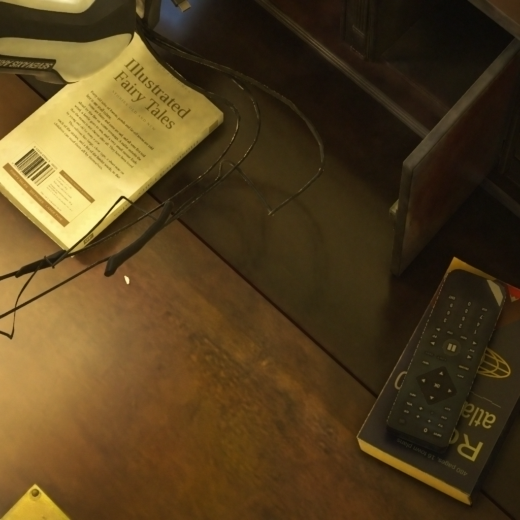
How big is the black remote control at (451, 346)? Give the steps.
Actual size ≈ 16.2 cm
Edge pixels: (413, 442), (480, 276)
Size in pixels = √((480 - 413)² + (442 - 276)²) = 179 px
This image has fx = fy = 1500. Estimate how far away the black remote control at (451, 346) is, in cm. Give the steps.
Distance = focal length × actual size / size in pixels = 1500 × 16.2 / 179 = 135.8 cm
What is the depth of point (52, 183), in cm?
140.3
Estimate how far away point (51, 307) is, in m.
1.40
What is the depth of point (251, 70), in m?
1.47
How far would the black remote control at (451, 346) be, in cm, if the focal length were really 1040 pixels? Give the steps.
Distance = focal length × actual size / size in pixels = 1040 × 16.2 / 179 = 94.1 cm
